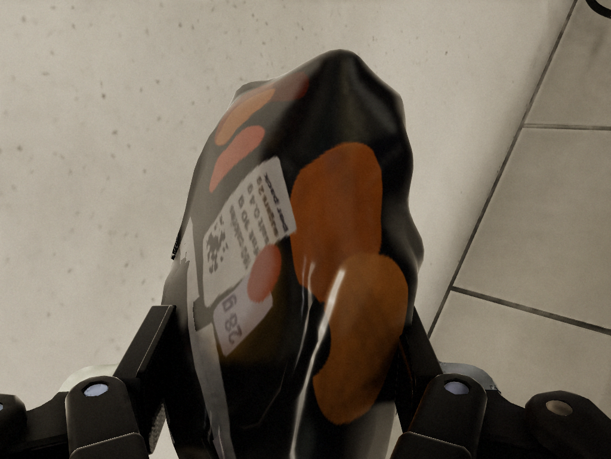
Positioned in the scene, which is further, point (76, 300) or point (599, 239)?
point (599, 239)

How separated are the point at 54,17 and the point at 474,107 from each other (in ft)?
1.302

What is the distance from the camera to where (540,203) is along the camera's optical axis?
54.4cm

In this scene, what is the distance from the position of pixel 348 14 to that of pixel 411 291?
12.68 inches

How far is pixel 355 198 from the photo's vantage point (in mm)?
133

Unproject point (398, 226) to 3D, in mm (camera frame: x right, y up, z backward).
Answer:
(24, 1, -141)

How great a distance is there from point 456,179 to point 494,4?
0.174 metres

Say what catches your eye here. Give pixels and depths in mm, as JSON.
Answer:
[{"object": "crumpled orange black bag", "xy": [335, 304], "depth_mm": 126}]

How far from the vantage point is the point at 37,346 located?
0.294m

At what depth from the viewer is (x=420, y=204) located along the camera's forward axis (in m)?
0.507

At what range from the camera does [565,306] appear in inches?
18.94

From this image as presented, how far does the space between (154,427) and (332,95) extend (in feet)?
0.307

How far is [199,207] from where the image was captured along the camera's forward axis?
164 mm

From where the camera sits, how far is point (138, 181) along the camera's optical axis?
0.317 metres

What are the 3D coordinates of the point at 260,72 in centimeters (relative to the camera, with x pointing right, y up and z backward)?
(-3.0, 10.4, -36.2)

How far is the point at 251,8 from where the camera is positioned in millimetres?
349

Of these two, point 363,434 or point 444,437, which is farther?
point 363,434

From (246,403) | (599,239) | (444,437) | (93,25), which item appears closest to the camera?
(444,437)
